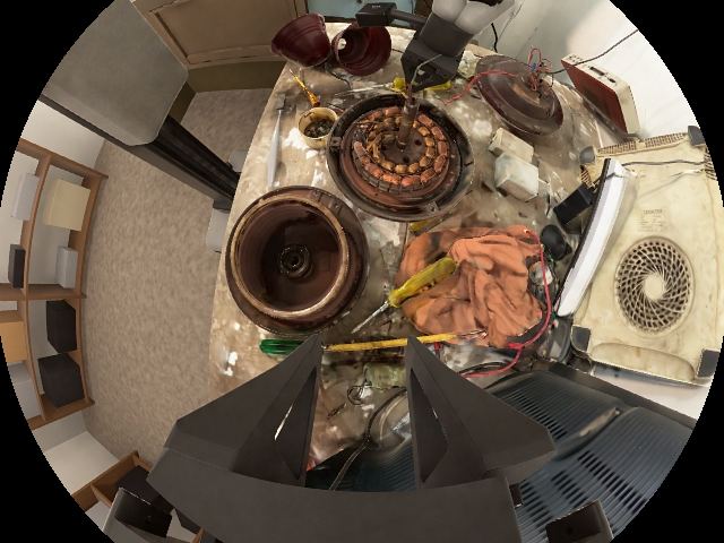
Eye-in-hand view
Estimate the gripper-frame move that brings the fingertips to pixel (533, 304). 22.7 cm to the right, 8.6 cm down and 15.5 cm forward
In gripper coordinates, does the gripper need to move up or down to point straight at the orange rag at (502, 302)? Down
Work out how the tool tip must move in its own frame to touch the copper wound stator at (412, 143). 5.8 cm to the right, 9.9 cm up and 24.6 cm forward
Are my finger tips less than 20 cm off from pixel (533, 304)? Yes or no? No
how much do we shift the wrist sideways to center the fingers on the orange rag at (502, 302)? 16.9 cm to the right
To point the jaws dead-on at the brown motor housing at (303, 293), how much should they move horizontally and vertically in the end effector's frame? 8.4 cm to the left and 9.5 cm down
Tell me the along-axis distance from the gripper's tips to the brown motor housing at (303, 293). ~20.1 cm
